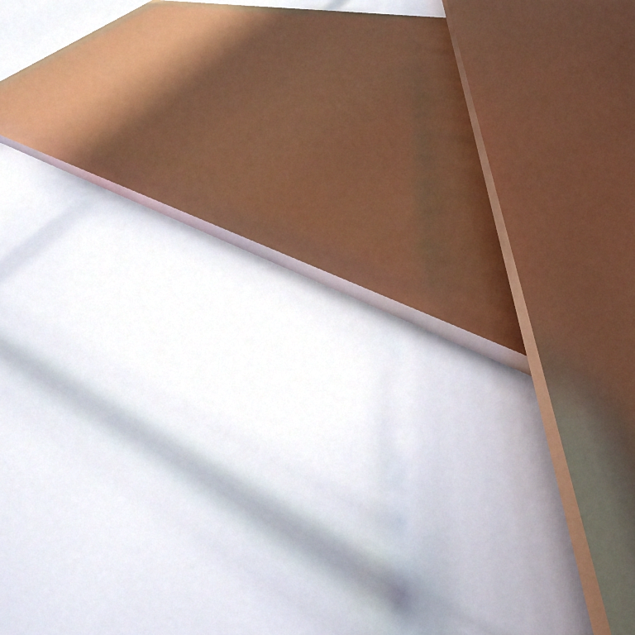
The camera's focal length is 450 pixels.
The depth at the surface at x=360, y=125 is 210 mm.
Of the surface at x=136, y=74 and the surface at x=121, y=174, the one sitting further away is the surface at x=136, y=74.
Of the surface at x=547, y=167 and the surface at x=432, y=234, the lower depth value goes to the surface at x=547, y=167.
The image puts the surface at x=54, y=68 at a depth of 347 mm.
Relative to the camera, the surface at x=461, y=47 sits at a depth of 188 mm.
